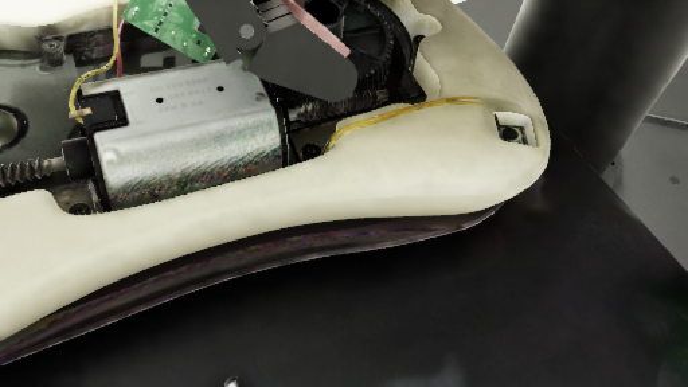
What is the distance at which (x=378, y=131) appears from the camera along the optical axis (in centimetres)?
27.7

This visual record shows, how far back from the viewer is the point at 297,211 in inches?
10.67

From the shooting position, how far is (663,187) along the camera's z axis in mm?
891

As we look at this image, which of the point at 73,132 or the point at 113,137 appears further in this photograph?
the point at 73,132

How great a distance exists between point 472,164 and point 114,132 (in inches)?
5.20

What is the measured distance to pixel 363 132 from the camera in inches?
10.85

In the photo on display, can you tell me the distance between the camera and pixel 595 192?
13.40 inches

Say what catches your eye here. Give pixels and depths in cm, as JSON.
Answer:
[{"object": "silver motor", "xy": [165, 125], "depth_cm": 25.1}]

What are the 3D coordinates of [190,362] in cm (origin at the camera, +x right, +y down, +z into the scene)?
(-5.8, 6.4, 27.0)

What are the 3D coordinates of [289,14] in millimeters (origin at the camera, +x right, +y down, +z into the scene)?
(-16, -54, 217)

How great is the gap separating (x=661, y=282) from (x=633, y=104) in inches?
17.11

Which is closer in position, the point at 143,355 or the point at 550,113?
the point at 143,355

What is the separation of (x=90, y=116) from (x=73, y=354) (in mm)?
89

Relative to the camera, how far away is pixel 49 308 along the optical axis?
0.806ft

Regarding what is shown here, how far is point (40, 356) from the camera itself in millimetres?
264

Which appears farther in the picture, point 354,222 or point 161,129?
point 354,222

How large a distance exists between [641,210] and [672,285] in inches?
23.26

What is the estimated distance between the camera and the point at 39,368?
0.262 m
